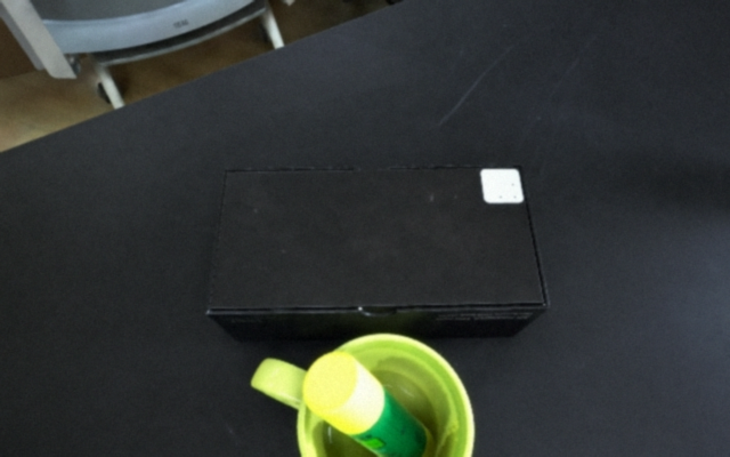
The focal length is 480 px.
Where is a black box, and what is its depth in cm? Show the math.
Position in the image: (381, 224)
Endpoints: (218, 243), (531, 238)
Size in pixels = sqrt((531 - 218)^2 + (243 - 238)^2) = 313 px
True size ≈ 19.4 cm
Depth = focal length * true size / size in pixels = 480 * 19.4 / 313 = 29.8 cm
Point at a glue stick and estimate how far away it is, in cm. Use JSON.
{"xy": [419, 442], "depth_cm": 27.2}
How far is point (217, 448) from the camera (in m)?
0.312
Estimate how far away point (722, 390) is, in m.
0.330
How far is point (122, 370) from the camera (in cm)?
33.3
